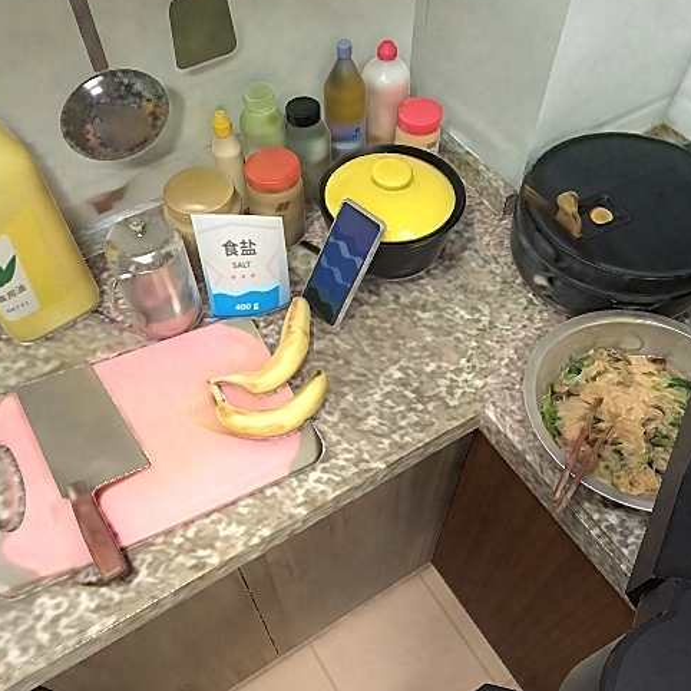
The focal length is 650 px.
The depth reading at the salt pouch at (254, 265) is 90.5 centimetres.
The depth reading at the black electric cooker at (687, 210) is 90.8 centimetres.
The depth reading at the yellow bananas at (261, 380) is 85.3 centimetres.
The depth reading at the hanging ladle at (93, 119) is 88.2 centimetres.
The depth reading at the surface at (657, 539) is 43.7 centimetres.
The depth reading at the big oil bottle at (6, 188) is 76.5 centimetres.
